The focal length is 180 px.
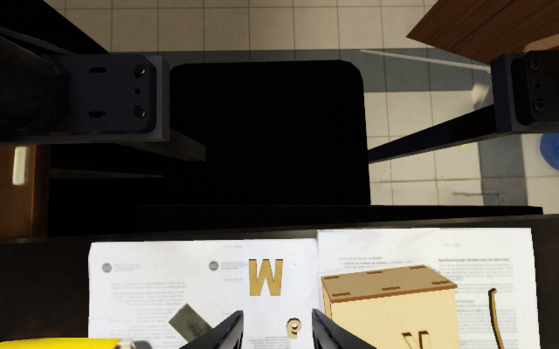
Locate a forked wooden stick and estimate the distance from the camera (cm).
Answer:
[493,317], 16.4 cm

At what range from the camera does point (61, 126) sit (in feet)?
0.506

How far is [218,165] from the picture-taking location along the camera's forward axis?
1.571 feet

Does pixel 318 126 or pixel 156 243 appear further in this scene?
pixel 318 126

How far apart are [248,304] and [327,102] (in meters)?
0.490

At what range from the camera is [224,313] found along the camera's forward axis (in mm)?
162

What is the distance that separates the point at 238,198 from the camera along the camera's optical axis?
475 millimetres

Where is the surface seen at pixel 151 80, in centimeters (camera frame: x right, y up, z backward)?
(-11.7, 8.6, -16.1)

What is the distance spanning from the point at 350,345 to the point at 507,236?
217 millimetres

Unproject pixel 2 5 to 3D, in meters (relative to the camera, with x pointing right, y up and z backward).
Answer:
(-1.106, 0.674, -0.702)

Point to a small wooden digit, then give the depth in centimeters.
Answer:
[293, 332], 16.2 centimeters

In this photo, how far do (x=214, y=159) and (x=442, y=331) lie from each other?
48.7 centimetres

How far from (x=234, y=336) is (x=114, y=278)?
14.7 cm

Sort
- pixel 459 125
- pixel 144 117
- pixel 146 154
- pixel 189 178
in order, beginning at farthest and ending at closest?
pixel 146 154, pixel 189 178, pixel 459 125, pixel 144 117

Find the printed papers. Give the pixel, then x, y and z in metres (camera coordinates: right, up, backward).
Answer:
(174,277), at (-0.097, -0.095, -0.163)

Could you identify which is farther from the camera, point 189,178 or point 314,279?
point 189,178

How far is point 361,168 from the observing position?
48.6 centimetres

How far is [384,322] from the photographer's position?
0.453 ft

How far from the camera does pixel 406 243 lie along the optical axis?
16.9cm

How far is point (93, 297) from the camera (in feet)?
0.526

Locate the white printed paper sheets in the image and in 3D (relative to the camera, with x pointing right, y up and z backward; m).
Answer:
(479, 272), at (0.192, -0.094, -0.169)
